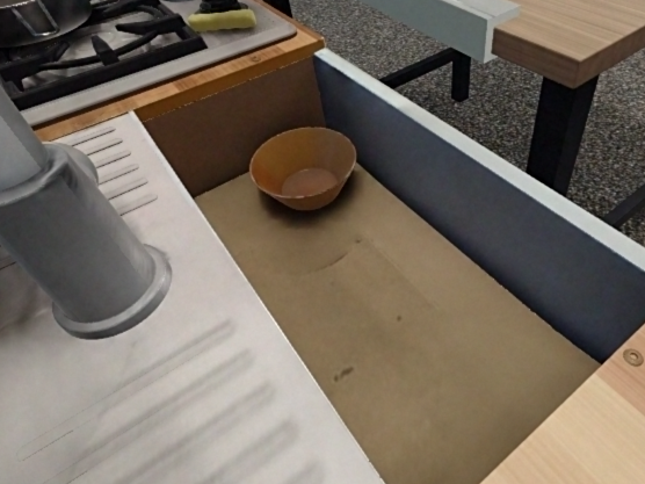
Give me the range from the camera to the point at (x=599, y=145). 39.5 inches
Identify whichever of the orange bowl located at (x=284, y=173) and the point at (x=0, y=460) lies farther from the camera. the orange bowl located at (x=284, y=173)
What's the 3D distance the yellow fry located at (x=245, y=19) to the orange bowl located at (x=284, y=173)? 5.1 inches
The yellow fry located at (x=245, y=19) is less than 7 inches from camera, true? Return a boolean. false
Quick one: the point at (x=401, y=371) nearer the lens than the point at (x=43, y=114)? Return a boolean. true
